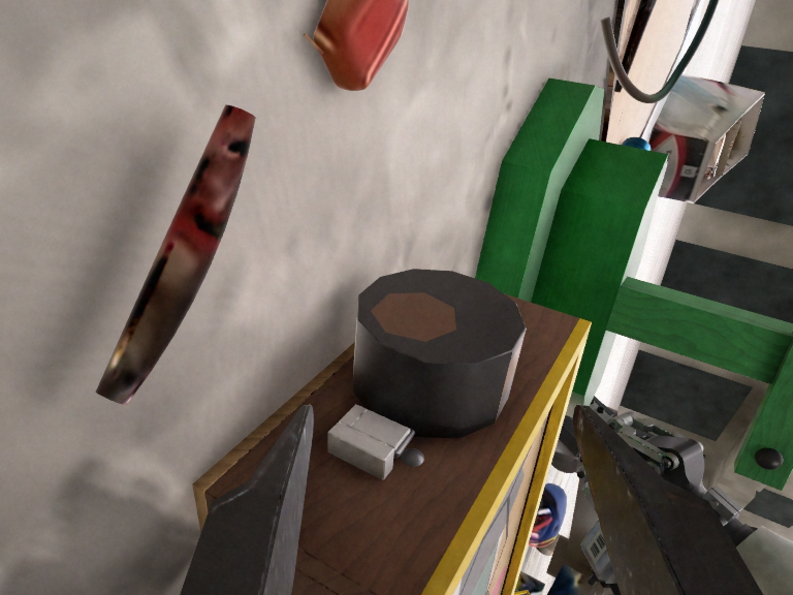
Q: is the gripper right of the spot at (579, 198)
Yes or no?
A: no
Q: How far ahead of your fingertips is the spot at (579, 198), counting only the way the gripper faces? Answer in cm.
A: 17 centimetres
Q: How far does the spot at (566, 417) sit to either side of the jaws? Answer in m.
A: 0.12 metres to the right
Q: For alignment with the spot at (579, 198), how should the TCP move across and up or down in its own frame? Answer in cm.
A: 8 centimetres to the right, then 1 centimetre down
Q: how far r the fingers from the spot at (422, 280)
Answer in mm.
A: 51 millimetres
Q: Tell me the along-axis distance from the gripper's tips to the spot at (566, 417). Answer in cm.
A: 25 centimetres
